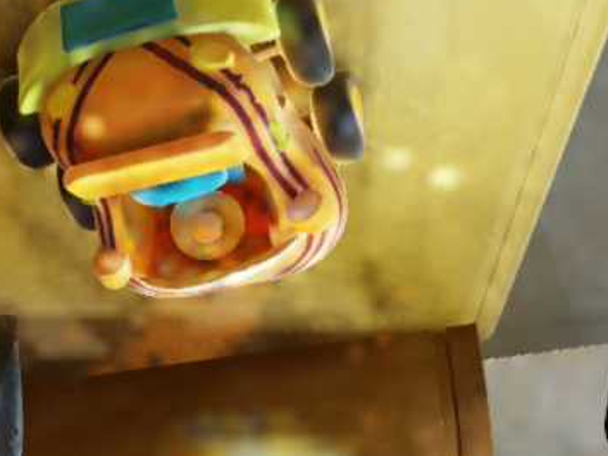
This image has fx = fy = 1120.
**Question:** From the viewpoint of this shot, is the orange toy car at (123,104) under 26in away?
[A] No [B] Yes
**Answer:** [B] Yes

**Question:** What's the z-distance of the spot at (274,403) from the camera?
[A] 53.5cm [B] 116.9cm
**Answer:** [A] 53.5cm

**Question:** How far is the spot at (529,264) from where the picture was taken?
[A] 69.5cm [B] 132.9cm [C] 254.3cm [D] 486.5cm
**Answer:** [A] 69.5cm

